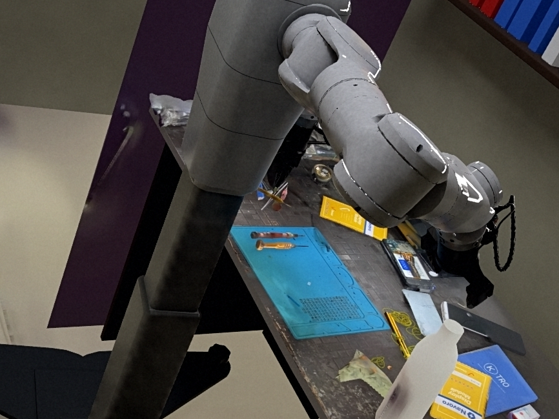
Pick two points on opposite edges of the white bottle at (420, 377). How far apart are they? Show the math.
Actual size ~ 6.9 cm
Edges: (403, 366), (440, 390)
Size in pixels = sqrt((440 - 403)**2 + (390 - 366)**2) = 44 px
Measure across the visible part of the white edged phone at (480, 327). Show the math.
Actual size ~ 19.5 cm
Edges: (441, 311), (524, 346)
Size in pixels = sqrt((524 - 441)**2 + (346 - 311)**2) = 90 px
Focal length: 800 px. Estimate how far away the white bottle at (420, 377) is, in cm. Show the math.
Distance from the camera = focal length * actual size / size in pixels = 800 * 6.9 / 44 = 125.5 cm
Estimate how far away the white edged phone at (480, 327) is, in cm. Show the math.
Distance from the camera = focal length * actual size / size in pixels = 800 * 19.5 / 90 = 173.3 cm
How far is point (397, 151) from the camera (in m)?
0.893
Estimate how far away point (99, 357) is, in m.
2.189
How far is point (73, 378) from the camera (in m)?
2.091
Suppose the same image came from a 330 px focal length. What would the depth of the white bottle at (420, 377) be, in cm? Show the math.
Distance from the camera = focal length * actual size / size in pixels = 330 * 6.9 / 44 = 51.8 cm
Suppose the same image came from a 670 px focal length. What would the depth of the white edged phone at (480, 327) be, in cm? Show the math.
Distance from the camera = focal length * actual size / size in pixels = 670 * 19.5 / 90 = 145.2 cm
